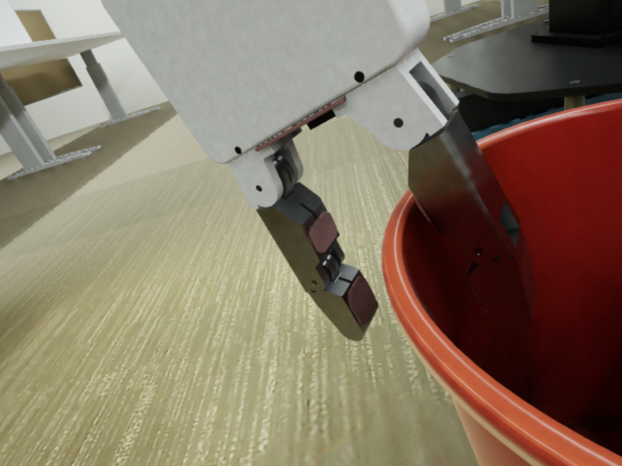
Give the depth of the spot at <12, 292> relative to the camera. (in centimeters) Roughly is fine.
It's 110 cm away.

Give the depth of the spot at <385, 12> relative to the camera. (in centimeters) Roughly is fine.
It's 16 cm away.

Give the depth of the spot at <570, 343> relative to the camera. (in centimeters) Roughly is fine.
It's 36 cm away.

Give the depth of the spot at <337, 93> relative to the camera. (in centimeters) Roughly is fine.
It's 20 cm away.

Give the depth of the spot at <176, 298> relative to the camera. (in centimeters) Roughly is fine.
It's 82 cm away.

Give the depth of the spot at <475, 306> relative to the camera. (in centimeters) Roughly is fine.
It's 31 cm away.

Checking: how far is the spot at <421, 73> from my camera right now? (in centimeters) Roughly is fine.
Close to 20 cm.

